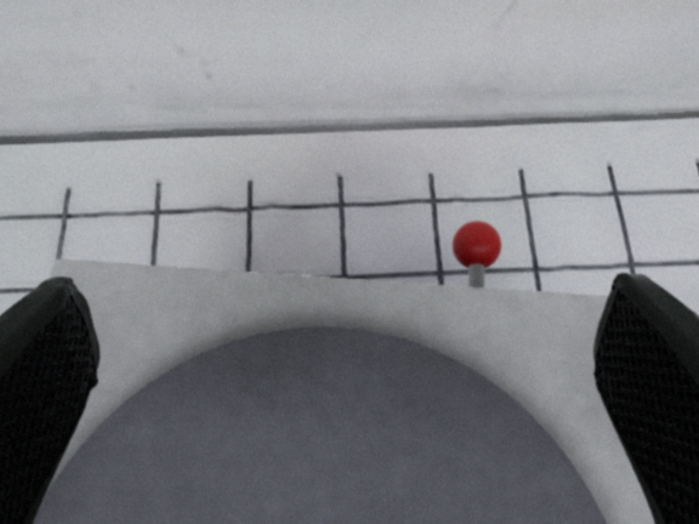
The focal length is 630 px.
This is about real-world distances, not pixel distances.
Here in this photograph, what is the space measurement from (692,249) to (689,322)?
24.4 cm

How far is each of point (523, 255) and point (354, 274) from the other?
85mm

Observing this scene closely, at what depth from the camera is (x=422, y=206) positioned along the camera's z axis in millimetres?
327

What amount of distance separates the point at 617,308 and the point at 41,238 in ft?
0.964

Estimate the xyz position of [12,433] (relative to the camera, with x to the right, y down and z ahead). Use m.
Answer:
(-0.053, 0.027, 0.100)

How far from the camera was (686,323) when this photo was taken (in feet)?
0.333

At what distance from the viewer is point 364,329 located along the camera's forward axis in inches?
7.11

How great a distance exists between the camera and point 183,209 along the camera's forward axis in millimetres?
330

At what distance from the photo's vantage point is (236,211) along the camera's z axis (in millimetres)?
329

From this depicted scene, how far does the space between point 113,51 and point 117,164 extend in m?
0.061

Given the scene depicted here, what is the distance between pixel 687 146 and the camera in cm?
33.8

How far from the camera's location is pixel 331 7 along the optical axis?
282 millimetres

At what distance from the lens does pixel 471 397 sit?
0.166 metres

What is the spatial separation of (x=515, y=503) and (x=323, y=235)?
0.623ft

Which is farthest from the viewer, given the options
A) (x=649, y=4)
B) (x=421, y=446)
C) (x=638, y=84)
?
(x=638, y=84)

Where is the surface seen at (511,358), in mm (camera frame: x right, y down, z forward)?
(45, 27, 177)

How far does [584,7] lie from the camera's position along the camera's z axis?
284 millimetres

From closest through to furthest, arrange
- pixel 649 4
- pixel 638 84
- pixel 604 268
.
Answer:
pixel 649 4 → pixel 604 268 → pixel 638 84

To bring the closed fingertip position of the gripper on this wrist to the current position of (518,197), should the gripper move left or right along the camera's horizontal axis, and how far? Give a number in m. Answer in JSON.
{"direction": "right", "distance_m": 0.087}

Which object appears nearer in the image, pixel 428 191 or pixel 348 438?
pixel 348 438

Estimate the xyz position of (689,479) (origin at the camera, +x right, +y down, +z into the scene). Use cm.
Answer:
(5.2, 3.3, 9.5)

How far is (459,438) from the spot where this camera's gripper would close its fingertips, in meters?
0.057

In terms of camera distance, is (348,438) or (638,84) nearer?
(348,438)

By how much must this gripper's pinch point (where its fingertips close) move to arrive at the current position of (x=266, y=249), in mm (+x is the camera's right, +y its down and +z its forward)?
(-43, -16, 194)

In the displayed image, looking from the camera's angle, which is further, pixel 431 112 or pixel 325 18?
pixel 431 112

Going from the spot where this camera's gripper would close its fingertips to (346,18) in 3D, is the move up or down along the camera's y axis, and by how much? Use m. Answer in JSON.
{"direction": "up", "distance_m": 0.120}

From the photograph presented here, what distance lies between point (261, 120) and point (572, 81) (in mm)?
171
